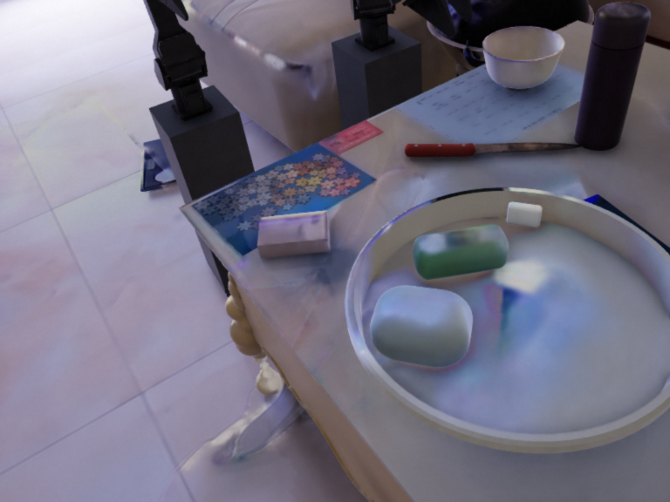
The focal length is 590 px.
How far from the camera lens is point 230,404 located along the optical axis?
1164mm

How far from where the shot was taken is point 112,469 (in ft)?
3.59

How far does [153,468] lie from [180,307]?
398 millimetres

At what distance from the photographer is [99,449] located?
1128mm

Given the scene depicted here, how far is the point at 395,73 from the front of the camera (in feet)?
4.10

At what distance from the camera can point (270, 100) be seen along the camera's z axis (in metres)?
1.56

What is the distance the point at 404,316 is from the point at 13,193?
1.69 meters

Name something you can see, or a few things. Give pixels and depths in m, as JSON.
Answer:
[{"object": "pale blue rounded block", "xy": [445, 316], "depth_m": 0.510}, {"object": "purple thermos flask", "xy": [593, 131], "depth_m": 0.824}, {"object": "blue flower-patterned rectangle", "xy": [300, 187], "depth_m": 0.865}, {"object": "white round container", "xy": [526, 50], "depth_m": 1.018}]

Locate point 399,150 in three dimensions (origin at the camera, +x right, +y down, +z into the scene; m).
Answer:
(0.100, -0.155, 0.905)

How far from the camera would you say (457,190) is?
81.7cm

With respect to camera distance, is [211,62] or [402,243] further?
[211,62]

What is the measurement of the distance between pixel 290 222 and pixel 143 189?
1.11 m

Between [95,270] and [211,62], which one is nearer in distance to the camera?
[95,270]

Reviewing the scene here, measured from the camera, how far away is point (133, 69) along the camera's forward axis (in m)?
2.37

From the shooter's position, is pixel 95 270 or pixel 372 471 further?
pixel 95 270

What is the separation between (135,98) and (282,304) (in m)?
1.74

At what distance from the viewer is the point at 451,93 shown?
100.9 centimetres

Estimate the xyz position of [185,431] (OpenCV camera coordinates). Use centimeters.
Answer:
(-28.8, 34.9, 113.3)
